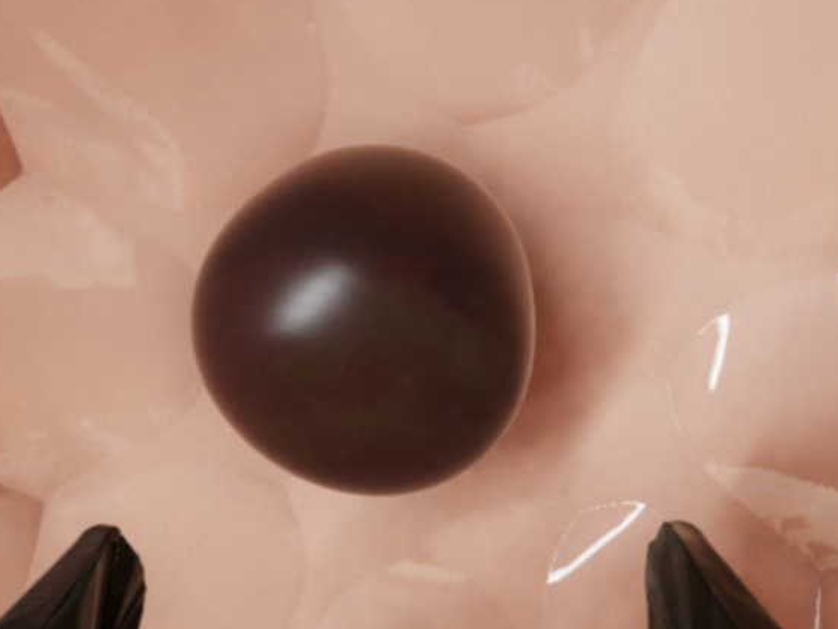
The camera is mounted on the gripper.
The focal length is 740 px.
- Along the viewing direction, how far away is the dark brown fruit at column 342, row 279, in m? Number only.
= 0.10
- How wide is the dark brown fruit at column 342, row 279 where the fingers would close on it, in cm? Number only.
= 5
